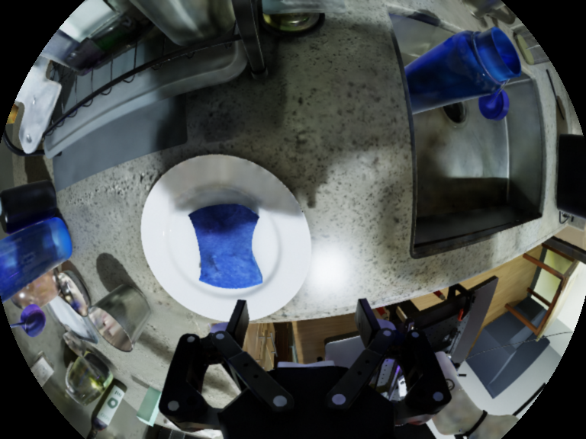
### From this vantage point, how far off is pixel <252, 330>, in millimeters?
Depth: 682 millimeters.

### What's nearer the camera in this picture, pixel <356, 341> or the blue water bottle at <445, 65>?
The blue water bottle at <445, 65>, it seems.

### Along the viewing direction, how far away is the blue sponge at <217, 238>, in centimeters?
It's 22.4 centimeters away.

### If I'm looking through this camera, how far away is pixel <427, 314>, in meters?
0.414 meters, roughly.

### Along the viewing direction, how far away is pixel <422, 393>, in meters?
0.062 meters from the camera.

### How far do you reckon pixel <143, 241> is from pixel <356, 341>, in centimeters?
Around 47.3 centimeters.

